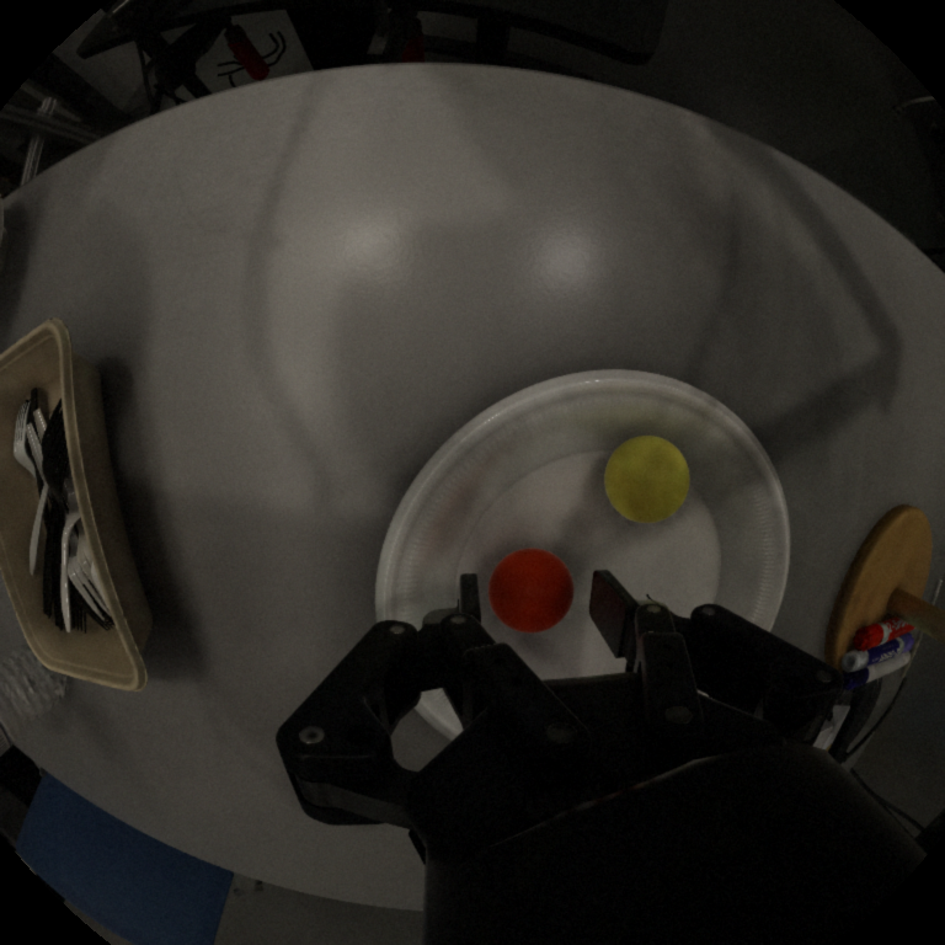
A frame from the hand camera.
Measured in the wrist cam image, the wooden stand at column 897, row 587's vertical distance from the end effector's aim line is 2.1in down.
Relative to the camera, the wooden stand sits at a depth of 8.1in.
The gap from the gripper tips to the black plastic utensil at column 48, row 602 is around 13.4in.
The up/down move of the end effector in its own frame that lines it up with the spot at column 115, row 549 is 0.2in up.
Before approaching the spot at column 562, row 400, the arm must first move 0.5in to the right and 3.1in up.
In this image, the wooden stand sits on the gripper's right.
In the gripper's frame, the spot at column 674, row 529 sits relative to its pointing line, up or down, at 0.6in up.
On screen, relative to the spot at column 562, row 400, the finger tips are lower.
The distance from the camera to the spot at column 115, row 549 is 6.8in.
